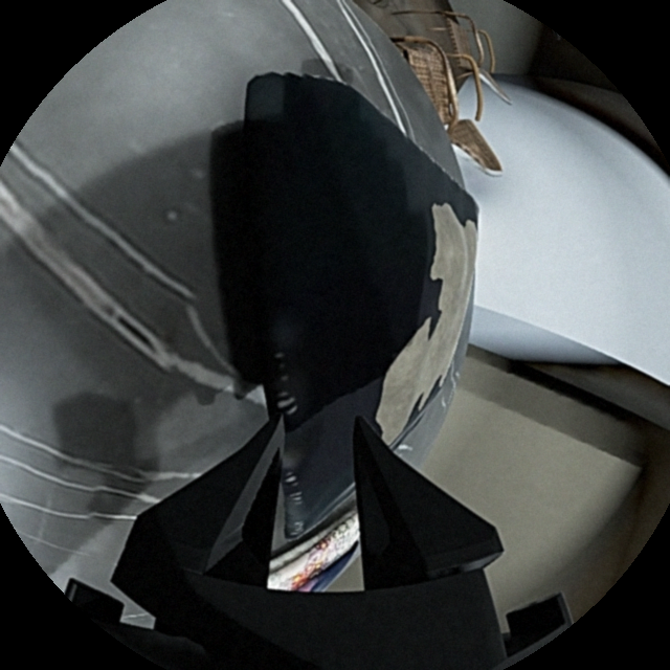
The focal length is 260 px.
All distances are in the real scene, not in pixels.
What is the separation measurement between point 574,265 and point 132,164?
51.12 inches

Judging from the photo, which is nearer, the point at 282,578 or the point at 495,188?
the point at 282,578

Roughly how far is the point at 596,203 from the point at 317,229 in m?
1.625

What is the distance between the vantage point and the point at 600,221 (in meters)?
0.685

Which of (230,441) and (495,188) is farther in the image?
(495,188)

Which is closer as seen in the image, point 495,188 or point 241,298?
point 241,298

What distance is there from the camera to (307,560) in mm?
216

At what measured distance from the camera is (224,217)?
8.5 centimetres

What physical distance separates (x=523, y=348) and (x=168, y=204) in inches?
51.54

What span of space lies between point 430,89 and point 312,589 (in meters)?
1.665

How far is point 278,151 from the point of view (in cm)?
6.2

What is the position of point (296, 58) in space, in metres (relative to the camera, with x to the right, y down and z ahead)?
(-0.018, -0.129, 0.069)

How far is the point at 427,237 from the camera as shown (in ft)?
0.379

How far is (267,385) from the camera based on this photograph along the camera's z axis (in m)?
0.097

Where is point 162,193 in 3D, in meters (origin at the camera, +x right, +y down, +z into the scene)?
(-0.058, -0.048, 0.064)

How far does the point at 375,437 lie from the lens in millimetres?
84

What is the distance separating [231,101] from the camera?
6.4cm
